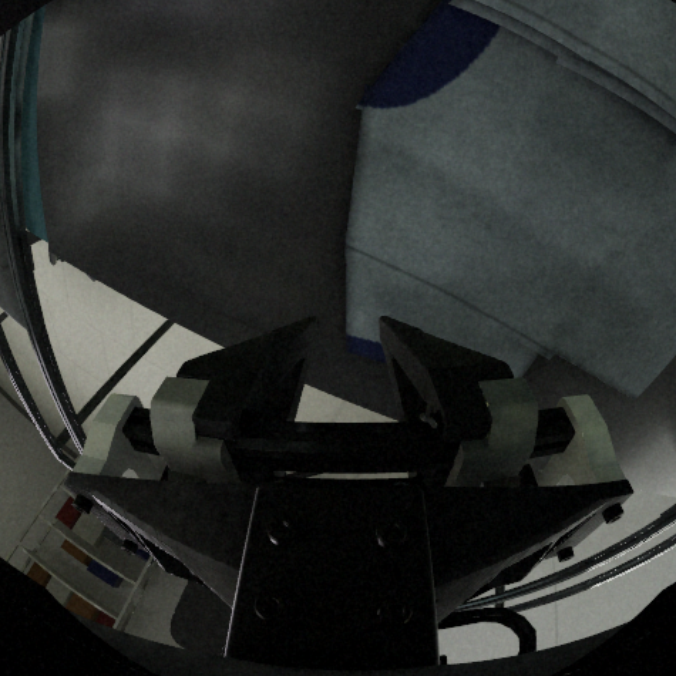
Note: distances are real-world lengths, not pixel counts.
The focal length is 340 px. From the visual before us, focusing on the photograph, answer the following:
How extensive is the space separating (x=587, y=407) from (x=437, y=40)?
147 millimetres

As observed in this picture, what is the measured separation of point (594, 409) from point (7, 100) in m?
0.395

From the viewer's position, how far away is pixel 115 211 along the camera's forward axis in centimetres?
19.0

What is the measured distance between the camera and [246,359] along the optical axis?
0.327 ft

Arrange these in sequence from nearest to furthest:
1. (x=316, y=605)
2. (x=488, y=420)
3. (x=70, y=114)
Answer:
(x=316, y=605)
(x=488, y=420)
(x=70, y=114)

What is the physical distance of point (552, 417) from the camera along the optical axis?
0.084 metres

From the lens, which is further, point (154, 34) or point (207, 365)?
point (154, 34)

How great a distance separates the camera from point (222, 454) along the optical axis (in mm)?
81

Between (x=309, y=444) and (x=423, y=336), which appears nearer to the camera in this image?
(x=309, y=444)

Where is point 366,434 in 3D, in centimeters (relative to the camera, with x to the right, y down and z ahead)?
(0.7, 2.5, 8.7)

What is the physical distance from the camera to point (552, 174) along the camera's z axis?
0.392ft

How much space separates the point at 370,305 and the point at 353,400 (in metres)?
0.083

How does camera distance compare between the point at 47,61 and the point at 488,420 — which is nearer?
the point at 488,420

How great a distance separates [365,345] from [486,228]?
95 mm

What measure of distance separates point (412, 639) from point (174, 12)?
241mm

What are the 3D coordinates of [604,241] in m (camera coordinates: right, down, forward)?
(0.128, -0.042, 0.125)

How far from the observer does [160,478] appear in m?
0.104

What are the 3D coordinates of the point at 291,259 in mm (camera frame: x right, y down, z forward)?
(-26, -43, 184)

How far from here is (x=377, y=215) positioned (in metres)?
0.154

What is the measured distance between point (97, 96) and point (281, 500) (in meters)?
0.244

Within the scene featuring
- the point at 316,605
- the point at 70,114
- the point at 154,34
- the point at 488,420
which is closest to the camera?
the point at 316,605

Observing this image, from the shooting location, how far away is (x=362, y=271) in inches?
6.83

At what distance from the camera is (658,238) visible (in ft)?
0.361
